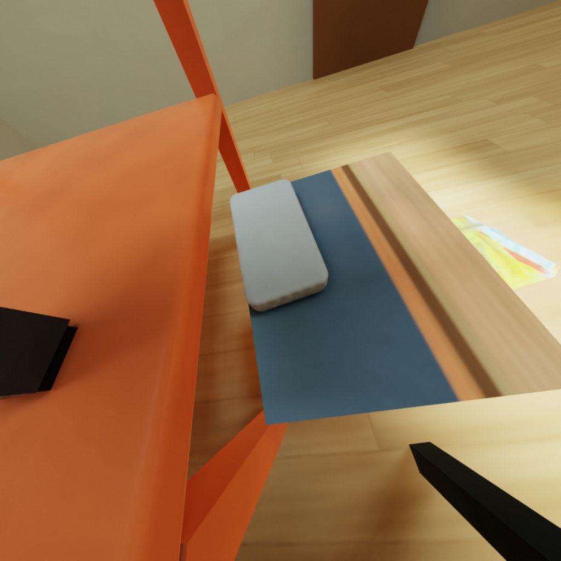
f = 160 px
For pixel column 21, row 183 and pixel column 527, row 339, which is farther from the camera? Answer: Pixel column 21, row 183 sits farther back.
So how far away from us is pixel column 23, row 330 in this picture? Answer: It's roughly 93mm from the lens.
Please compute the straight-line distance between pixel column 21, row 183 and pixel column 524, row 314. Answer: About 627mm, straight-line.
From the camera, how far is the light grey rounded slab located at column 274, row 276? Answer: Roughly 115mm from the viewpoint.
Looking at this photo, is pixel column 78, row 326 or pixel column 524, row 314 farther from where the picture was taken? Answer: Pixel column 78, row 326, by depth.
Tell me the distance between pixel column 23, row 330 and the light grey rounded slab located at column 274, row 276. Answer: Around 146mm.
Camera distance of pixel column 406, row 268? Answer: 120mm or so.
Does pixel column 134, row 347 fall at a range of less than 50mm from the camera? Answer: no
